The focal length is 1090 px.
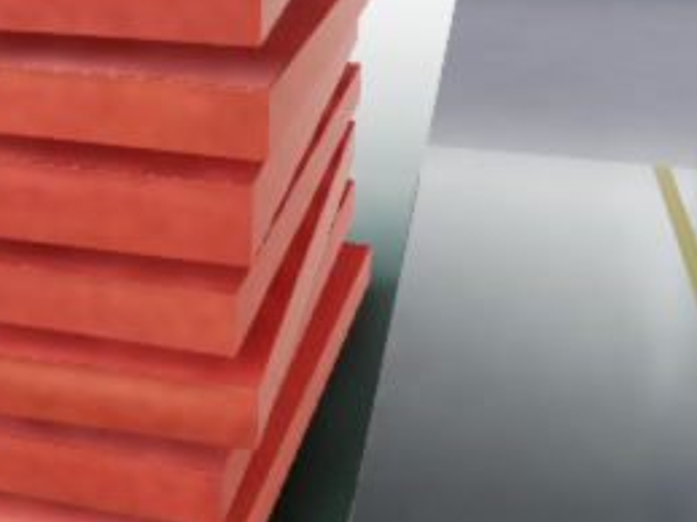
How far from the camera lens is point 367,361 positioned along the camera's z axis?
0.550 m

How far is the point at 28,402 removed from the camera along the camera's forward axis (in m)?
0.371

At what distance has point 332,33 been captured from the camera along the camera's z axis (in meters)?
0.405

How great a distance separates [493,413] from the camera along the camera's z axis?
1858 mm

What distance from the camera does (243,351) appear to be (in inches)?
14.81

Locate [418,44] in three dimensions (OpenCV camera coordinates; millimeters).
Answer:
(68, -219, 1092)

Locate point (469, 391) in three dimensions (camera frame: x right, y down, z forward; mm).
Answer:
(201, 219, 1911)

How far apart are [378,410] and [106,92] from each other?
1.561 meters

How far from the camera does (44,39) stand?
342 millimetres

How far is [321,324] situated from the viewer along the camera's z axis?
534 millimetres

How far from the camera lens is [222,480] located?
37.6 centimetres

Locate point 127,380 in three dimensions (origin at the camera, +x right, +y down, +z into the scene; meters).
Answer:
(-0.074, 0.039, 0.362)

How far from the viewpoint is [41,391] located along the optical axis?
368 mm

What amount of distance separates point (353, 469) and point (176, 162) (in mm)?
186
